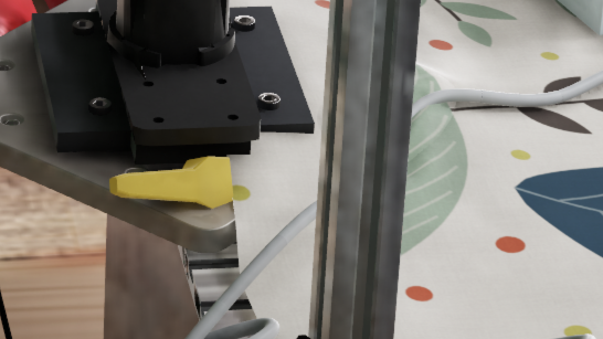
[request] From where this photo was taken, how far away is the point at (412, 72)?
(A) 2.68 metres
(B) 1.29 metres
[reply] B
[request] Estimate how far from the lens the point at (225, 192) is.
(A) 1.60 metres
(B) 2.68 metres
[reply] A
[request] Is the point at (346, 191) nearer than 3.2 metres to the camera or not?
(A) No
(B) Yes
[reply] B
